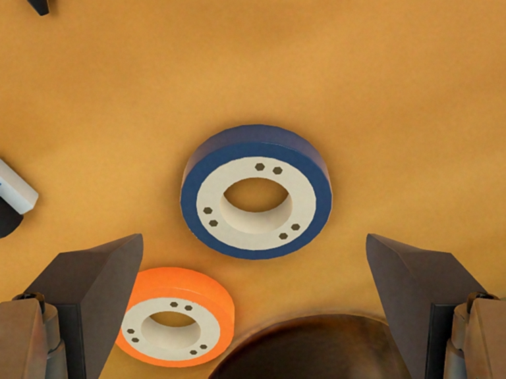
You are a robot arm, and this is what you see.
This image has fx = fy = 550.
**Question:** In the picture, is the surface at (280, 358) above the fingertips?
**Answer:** no

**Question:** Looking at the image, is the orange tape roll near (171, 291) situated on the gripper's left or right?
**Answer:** left

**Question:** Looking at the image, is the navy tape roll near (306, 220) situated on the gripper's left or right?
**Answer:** right

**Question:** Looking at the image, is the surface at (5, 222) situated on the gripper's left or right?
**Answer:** left

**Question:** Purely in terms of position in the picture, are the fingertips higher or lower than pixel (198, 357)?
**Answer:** higher

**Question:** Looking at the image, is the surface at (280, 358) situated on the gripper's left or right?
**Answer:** right

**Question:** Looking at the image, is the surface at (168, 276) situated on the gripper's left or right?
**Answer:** left

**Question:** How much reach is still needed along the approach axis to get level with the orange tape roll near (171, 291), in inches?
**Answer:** 1.8

